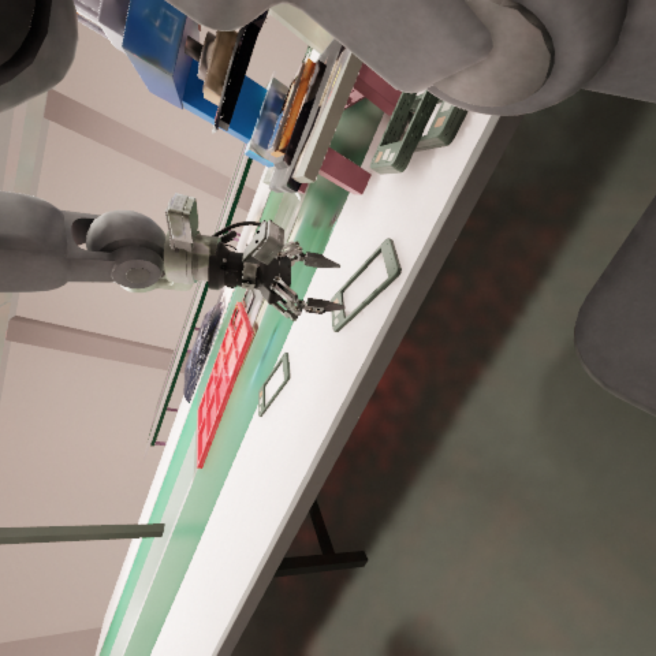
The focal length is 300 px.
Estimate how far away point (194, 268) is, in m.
0.394
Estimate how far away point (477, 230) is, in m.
1.256
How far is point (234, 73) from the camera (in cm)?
55.0
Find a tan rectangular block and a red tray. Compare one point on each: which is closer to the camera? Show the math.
Tan rectangular block: at (216, 53), depth ≈ 53.3 cm
Red tray: at (231, 356), depth ≈ 117.8 cm
Comparison: 53.3 < 117.8
Closer to the camera: tan rectangular block
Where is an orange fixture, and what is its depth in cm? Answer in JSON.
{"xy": [301, 110], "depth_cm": 58.9}
